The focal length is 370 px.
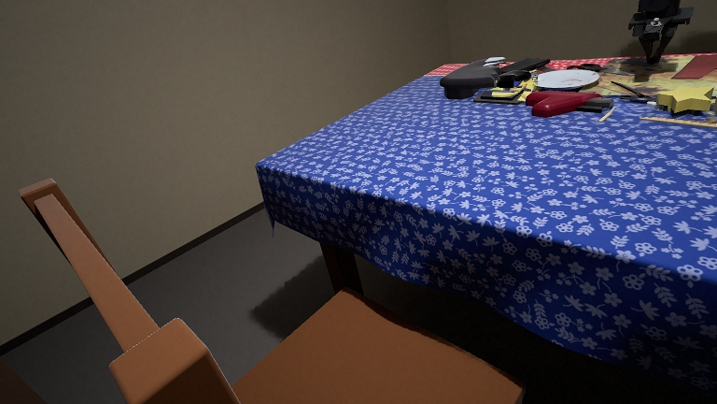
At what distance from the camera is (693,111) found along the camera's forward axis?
0.65m

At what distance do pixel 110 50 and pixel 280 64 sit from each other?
826mm

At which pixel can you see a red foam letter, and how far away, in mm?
(708,62), 840 mm

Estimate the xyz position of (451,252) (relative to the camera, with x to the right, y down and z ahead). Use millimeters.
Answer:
(141, 76, 561)

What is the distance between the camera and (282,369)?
0.70 meters

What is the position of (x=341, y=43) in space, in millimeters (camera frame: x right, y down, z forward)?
(-110, -1010, 2359)

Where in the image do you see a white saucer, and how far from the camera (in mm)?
(552, 78), 948 mm

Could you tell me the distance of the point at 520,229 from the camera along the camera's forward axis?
18.56 inches

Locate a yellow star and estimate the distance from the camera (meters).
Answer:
[698, 95], 0.639 meters

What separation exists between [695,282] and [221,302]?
1.58m

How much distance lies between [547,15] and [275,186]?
2528mm

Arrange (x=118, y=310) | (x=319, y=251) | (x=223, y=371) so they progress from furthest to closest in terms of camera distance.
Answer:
(x=319, y=251)
(x=223, y=371)
(x=118, y=310)

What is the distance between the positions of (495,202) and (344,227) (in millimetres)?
303

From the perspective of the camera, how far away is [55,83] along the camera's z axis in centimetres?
147.3

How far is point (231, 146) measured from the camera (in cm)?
203.5

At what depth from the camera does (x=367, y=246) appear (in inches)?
27.79

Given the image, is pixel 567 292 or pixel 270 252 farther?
pixel 270 252

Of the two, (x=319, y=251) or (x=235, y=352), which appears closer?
(x=235, y=352)

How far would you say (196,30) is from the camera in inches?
69.75

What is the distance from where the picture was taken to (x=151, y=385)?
0.486ft

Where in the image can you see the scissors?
(594, 65)
